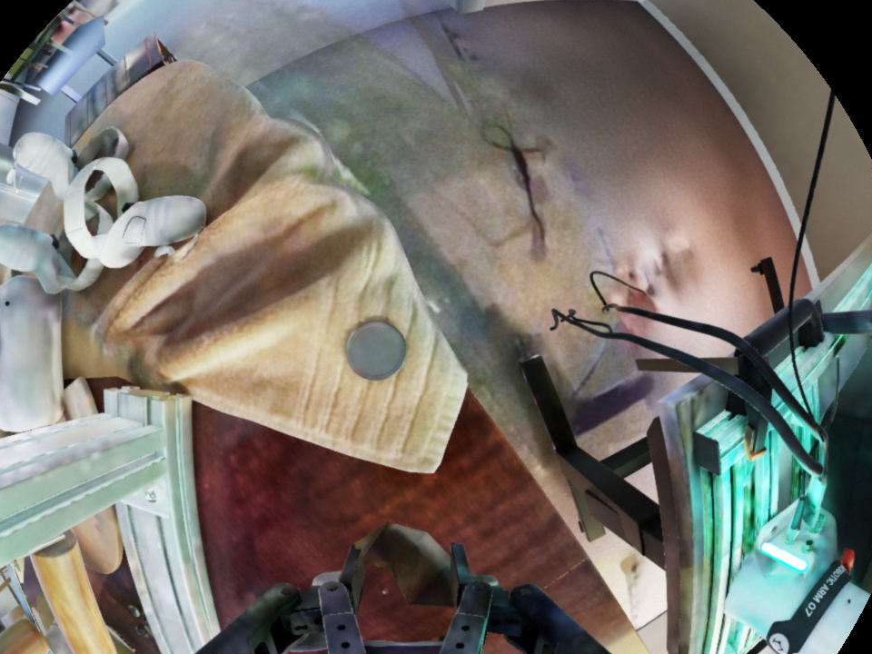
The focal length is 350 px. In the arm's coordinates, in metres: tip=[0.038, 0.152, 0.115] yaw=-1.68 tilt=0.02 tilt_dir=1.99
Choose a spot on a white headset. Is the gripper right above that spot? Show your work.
White headset: pixel (26, 364)
Where the gripper would land: (410, 494)
Error right in the picture ≈ -0.383 m
Error up in the picture ≈ 0.107 m
Picture right, in the arm's axes = (cos(yaw), sin(yaw)) = (cos(-1.68), sin(-1.68)) = (-0.109, -0.994)
Picture up, in the arm's axes = (-sin(yaw), cos(yaw)) = (0.994, -0.109)
Move = error right × picture right + error up × picture up = -0.383 × (-0.109, -0.994) + 0.107 × (0.994, -0.109) = (0.148, 0.369) m
Target = tip + move = (0.038, 0.152) + (0.148, 0.369) = (0.186, 0.521) m
Distance to move = √(0.148² + 0.369²) = 0.398 m
Lined up (within 0.02 m)? 0.398 ≥ 0.02, so no
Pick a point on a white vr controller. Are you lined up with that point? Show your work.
White vr controller: pixel (173, 225)
Where the gripper would land: (410, 494)
Error right in the picture ≈ -0.182 m
Error up in the picture ≈ 0.210 m
Picture right, in the arm's axes = (cos(yaw), sin(yaw)) = (cos(-1.68), sin(-1.68)) = (-0.109, -0.994)
Picture up, in the arm's axes = (-sin(yaw), cos(yaw)) = (0.994, -0.109)
Move = error right × picture right + error up × picture up = -0.182 × (-0.109, -0.994) + 0.210 × (0.994, -0.109) = (0.229, 0.158) m
Target = tip + move = (0.038, 0.152) + (0.229, 0.158) = (0.267, 0.310) m
Distance to move = √(0.229² + 0.158²) = 0.278 m
Lined up (within 0.02 m)? 0.278 ≥ 0.02, so no
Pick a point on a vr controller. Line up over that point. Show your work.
Vr controller: pixel (41, 258)
Where the gripper would land: (410, 494)
Error right in the picture ≈ -0.336 m
Error up in the picture ≈ 0.205 m
Picture right, in the arm's axes = (cos(yaw), sin(yaw)) = (cos(-1.68), sin(-1.68)) = (-0.109, -0.994)
Picture up, in the arm's axes = (-sin(yaw), cos(yaw)) = (0.994, -0.109)
Move = error right × picture right + error up × picture up = -0.336 × (-0.109, -0.994) + 0.205 × (0.994, -0.109) = (0.240, 0.312) m
Target = tip + move = (0.038, 0.152) + (0.240, 0.312) = (0.278, 0.464) m
Distance to move = √(0.240² + 0.312²) = 0.394 m
Lined up before moving (within 0.02 m)? 0.394 ≥ 0.02, so no
